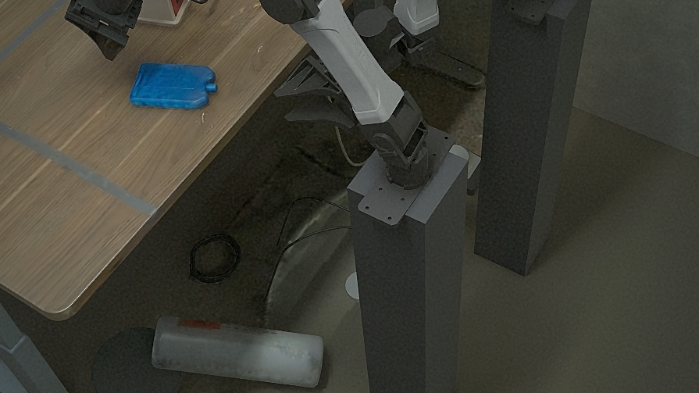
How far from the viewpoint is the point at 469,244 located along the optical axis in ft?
8.024

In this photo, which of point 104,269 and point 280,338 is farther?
point 280,338

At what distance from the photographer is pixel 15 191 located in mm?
1532

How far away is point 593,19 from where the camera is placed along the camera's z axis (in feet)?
7.940

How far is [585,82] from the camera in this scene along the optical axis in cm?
259.5

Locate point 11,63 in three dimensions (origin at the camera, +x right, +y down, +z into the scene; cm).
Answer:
(-60.3, -23.7, 170.5)

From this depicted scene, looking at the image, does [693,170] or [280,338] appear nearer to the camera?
[280,338]

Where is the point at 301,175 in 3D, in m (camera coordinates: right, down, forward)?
(-0.132, -0.058, 2.615)

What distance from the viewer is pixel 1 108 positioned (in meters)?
1.641

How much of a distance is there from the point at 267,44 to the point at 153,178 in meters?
0.334

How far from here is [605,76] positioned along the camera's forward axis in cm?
253.8

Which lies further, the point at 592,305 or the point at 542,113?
the point at 592,305

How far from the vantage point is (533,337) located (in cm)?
227.8

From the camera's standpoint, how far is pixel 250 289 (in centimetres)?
241.0

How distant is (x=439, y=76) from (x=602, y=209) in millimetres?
622

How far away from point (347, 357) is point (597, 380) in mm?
583

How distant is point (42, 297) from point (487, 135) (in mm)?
1019
